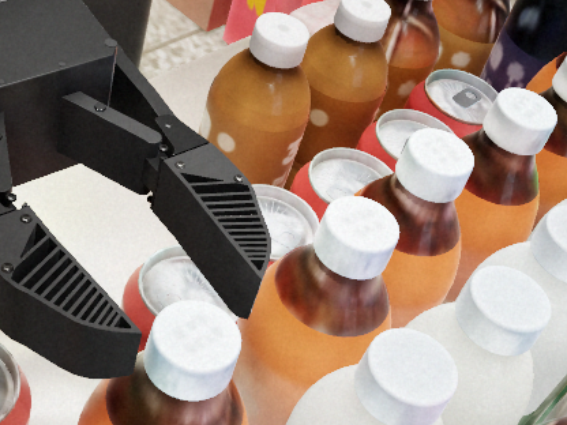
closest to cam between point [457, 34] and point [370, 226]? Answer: point [370, 226]
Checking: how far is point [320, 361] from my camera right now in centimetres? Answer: about 39.3 centimetres
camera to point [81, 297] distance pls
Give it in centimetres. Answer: about 29.9 centimetres
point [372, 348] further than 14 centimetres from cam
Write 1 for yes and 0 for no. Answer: 1
